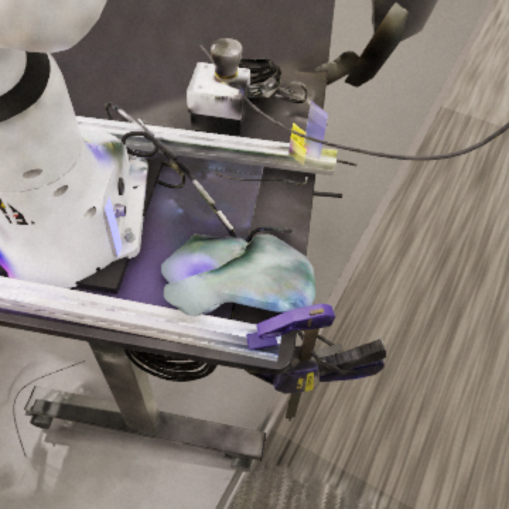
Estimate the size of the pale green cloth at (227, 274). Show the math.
Actual span ≈ 16.4 cm
Endpoints: (165, 277), (313, 270)
Span in the image = √((313 − 165)² + (277 − 270)²) = 148 px
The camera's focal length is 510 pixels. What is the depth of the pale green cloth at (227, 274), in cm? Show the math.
Depth = focal length × actual span / span in the image = 510 × 16.4 / 148 = 56.5 cm
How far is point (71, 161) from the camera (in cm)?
47.5
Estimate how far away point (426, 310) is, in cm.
160.6
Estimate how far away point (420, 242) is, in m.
1.768
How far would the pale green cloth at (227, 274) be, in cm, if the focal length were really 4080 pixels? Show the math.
Depth = focal length × actual span / span in the image = 4080 × 16.4 / 148 = 452.1 cm
